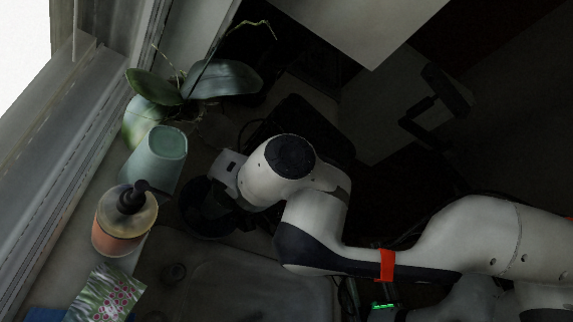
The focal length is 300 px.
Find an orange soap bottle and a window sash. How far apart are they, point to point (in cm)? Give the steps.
Orange soap bottle: at (128, 230), depth: about 33.6 cm
Window sash: at (34, 252), depth: about 33.3 cm
Gap across the image: about 10.5 cm
Depth gap = 33.6 - 33.3 = 0.3 cm
Straight-line distance = sqrt(gap across the image^2 + depth gap^2) = sqrt(10.5^2 + 0.3^2) = 10.5 cm
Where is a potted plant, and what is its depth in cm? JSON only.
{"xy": [180, 106], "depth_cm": 47.2}
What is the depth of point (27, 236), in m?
0.335
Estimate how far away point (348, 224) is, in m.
2.243
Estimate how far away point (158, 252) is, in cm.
69.5
